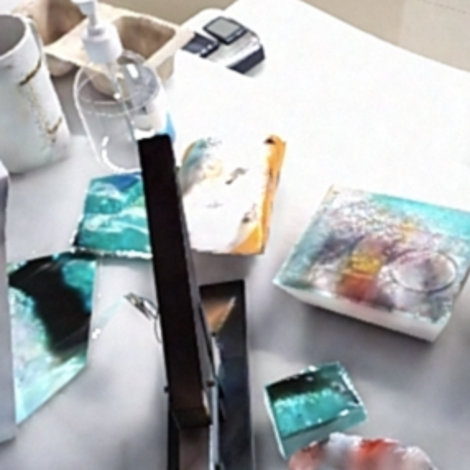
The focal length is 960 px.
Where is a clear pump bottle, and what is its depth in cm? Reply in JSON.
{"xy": [138, 104], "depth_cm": 81.6}
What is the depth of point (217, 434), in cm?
62.5
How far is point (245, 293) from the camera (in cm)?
74.6
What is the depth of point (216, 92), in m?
0.929
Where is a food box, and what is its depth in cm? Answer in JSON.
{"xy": [396, 273], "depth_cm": 68.6}
